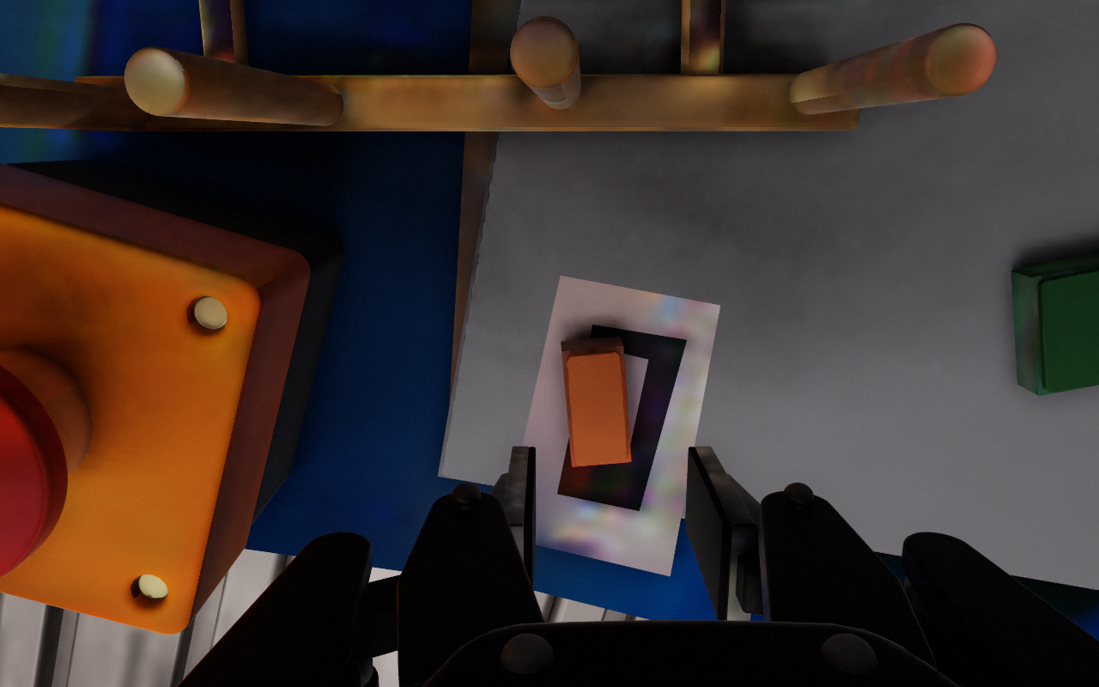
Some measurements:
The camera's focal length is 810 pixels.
The orange toy brick at pixel <587, 363> is roughly 1.6 centimetres across.
The camera sees the wooden rack at a depth of 10.6 centimetres.
Going straight from the brown sheet at pixel <471, 199> to the orange toy brick at pixel <587, 363> covers 5.1 centimetres.
In real life, the orange toy brick at pixel <587, 363> is about 3.3 centimetres long.
